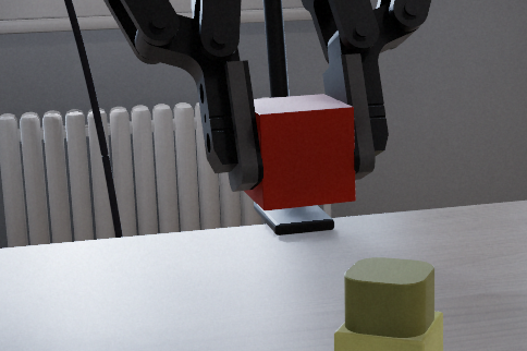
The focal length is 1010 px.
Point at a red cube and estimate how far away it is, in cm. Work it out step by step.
Position in the image: (301, 133)
Edges: (261, 153), (353, 150)
Apparent span = sqrt((353 - 261)^2 + (153 - 150)^2) = 92 px
True span: about 2.9 cm
Distance = focal length * true span / apparent span = 1010 * 2.9 / 92 = 31.8 cm
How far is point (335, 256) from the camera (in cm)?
54.3
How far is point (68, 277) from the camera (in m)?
0.52
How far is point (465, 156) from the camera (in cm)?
223.4
